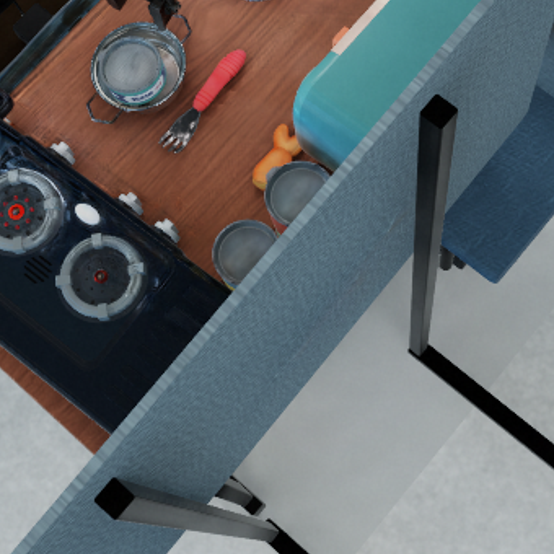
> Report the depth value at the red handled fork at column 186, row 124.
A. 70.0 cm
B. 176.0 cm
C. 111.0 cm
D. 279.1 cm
C
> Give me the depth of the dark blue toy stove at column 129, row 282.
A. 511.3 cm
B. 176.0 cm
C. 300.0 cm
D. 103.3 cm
D
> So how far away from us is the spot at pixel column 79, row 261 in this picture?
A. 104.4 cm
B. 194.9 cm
A
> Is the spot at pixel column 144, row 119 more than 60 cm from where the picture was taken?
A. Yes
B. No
A
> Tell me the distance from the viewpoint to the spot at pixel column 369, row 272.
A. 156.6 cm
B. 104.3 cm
B
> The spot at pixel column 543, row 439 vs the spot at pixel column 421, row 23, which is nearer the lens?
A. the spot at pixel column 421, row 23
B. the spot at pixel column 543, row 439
A
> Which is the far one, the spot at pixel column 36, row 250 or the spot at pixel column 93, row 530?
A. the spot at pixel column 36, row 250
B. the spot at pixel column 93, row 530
A
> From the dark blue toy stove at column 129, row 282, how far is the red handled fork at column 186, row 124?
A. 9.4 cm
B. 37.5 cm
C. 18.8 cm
C
